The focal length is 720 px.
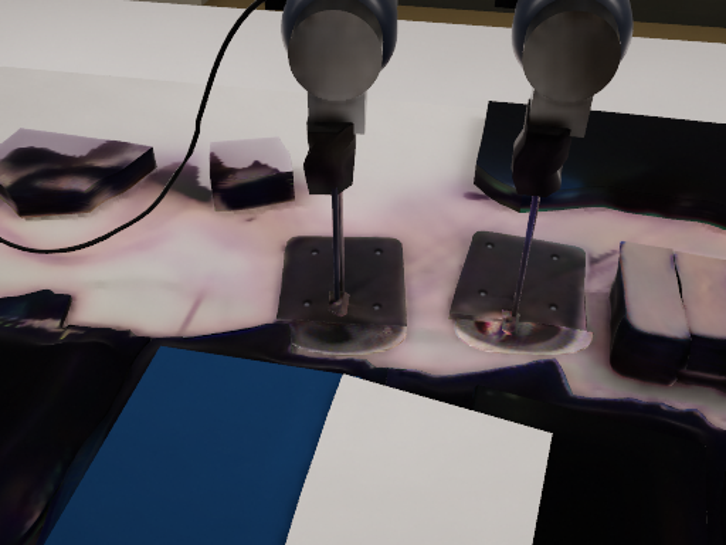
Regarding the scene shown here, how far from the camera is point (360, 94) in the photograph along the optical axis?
734mm

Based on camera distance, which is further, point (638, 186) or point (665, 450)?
point (638, 186)

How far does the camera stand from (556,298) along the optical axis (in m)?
1.00

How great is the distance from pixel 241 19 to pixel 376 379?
441 mm

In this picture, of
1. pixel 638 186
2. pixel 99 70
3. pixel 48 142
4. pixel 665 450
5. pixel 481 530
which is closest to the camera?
pixel 481 530

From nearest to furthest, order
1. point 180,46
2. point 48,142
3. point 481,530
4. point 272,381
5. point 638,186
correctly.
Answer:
point 481,530 < point 272,381 < point 638,186 < point 48,142 < point 180,46

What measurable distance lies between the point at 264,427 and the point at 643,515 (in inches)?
15.73

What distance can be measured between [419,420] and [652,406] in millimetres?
276

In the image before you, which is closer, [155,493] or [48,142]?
[155,493]

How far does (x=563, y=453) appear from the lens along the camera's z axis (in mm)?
760

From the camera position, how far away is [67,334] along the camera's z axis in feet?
3.08

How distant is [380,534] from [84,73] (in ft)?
4.26

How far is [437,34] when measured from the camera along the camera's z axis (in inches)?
69.13

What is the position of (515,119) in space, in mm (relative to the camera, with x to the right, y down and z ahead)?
(284, -284, 1332)

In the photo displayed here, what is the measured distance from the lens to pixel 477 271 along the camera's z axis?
1.04m

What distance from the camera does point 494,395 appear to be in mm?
822

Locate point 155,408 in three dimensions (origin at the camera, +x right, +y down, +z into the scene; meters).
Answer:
(-0.235, 0.153, 0.810)

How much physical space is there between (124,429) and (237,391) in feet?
0.42

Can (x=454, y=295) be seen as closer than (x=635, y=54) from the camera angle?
Yes

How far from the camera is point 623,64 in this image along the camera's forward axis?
5.329ft

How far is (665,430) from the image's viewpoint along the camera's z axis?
787 millimetres

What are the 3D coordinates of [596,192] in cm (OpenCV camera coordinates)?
(38.1, -13.1, 116.7)

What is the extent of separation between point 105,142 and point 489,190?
67.6 centimetres
